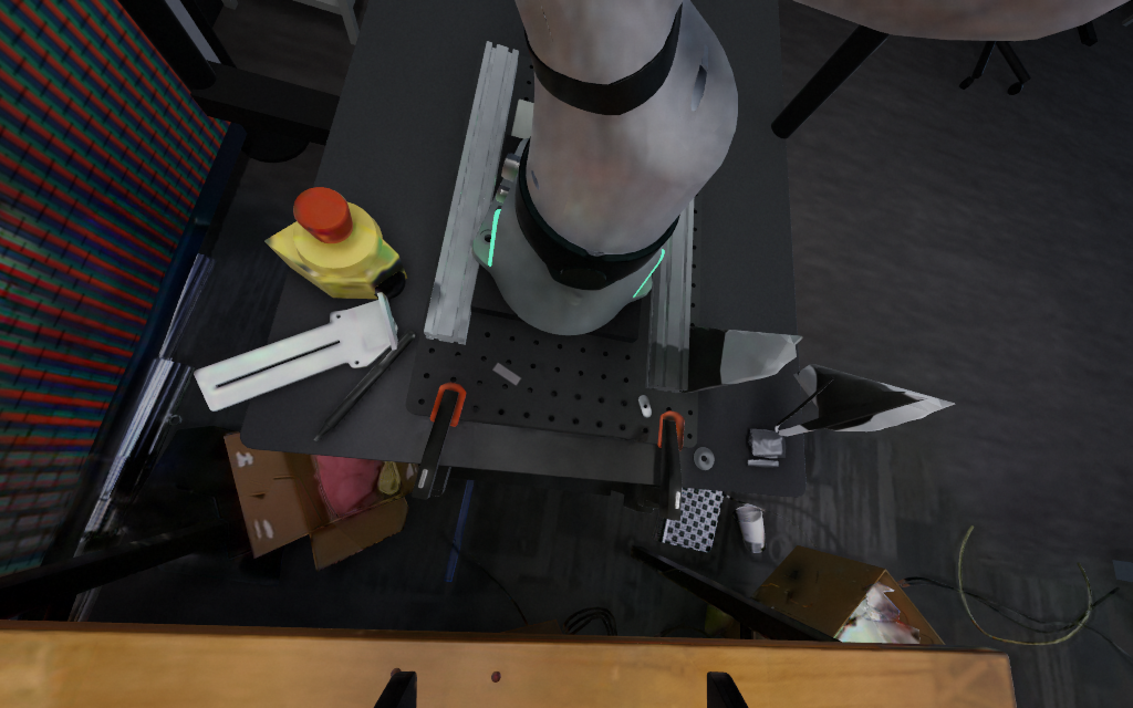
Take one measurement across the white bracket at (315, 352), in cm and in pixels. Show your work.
Actual size ~ 17.6 cm
Opposite edges: (204, 397), (394, 321)
Apparent size = sqrt((394 - 204)**2 + (397 - 321)**2) = 205 px
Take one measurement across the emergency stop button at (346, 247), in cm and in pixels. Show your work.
Actual size ~ 8.5 cm
Opposite edges: (317, 287), (370, 216)
Apparent size = sqrt((370 - 317)**2 + (287 - 216)**2) = 89 px
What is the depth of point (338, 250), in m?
0.35
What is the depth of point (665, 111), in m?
0.17
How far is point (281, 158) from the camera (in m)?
1.26
